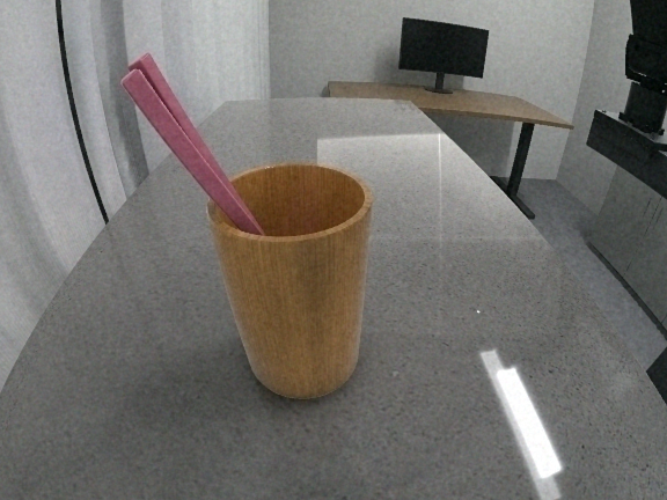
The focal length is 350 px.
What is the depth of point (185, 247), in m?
0.33
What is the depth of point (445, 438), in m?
0.19
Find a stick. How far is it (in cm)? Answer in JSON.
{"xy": [228, 205], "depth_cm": 14.2}
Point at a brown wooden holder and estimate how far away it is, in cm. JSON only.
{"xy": [293, 265], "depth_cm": 14.1}
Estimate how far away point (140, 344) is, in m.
0.22
